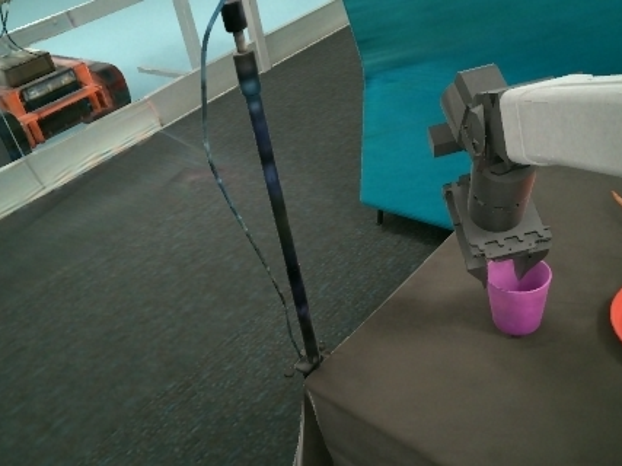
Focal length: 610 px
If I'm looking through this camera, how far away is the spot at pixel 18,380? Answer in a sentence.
From where the picture was taken, the spot at pixel 18,380 is about 1.68 metres away.

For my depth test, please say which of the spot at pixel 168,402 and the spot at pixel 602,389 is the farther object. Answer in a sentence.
Of the spot at pixel 168,402 and the spot at pixel 602,389, the one farther from the camera is the spot at pixel 168,402.

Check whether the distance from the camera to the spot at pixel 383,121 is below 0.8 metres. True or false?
False

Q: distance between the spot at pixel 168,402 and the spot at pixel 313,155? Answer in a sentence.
distance from the spot at pixel 168,402 to the spot at pixel 313,155 is roughly 1.28 metres

